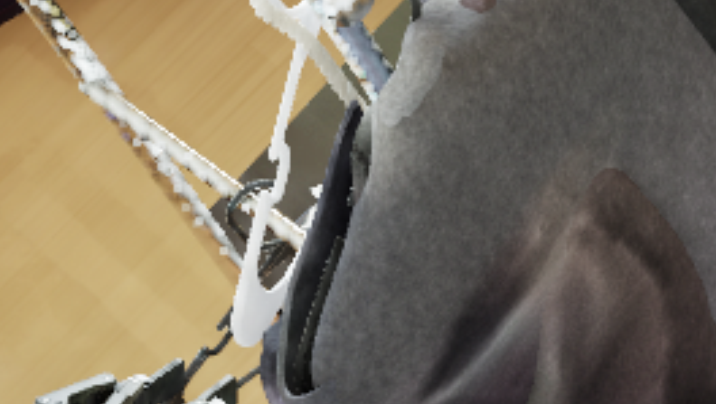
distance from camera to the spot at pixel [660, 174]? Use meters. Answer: 2.87
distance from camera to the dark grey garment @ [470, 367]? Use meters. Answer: 2.76
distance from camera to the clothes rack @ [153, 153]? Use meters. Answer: 3.75
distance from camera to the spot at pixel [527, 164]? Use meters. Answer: 2.72
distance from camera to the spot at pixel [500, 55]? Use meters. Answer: 2.67
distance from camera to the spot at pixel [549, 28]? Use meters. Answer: 2.70
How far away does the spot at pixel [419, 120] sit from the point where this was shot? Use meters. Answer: 2.62
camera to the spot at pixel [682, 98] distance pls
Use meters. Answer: 2.86
